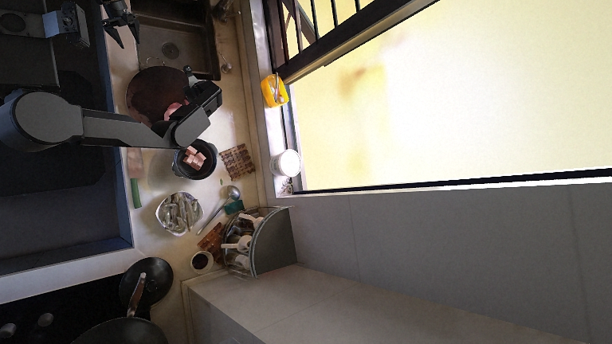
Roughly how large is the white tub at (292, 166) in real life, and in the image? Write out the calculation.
Physical size: about 15.1 cm
Edge pixels: (269, 163), (301, 163)
Apparent size = 301 - 269 = 32 px
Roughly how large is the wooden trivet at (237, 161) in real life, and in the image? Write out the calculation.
Physical size: about 15.4 cm
Edge pixels: (232, 148), (244, 176)
Apparent size = sqrt((244 - 232)^2 + (176 - 148)^2) = 30 px
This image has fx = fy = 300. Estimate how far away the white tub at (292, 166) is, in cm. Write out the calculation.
Distance from the camera = focal length * physical size / apparent size = 300 * 15.1 / 32 = 141.6 cm
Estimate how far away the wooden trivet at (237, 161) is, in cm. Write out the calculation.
Distance from the camera = focal length * physical size / apparent size = 300 * 15.4 / 30 = 154.0 cm
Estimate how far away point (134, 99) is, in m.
1.221
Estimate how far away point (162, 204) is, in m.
1.233
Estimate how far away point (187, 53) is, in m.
1.551
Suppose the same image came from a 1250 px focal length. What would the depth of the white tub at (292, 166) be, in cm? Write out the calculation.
Distance from the camera = focal length * physical size / apparent size = 1250 * 15.1 / 32 = 589.8 cm
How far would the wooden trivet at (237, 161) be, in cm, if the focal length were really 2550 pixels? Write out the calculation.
Distance from the camera = focal length * physical size / apparent size = 2550 * 15.4 / 30 = 1309.0 cm
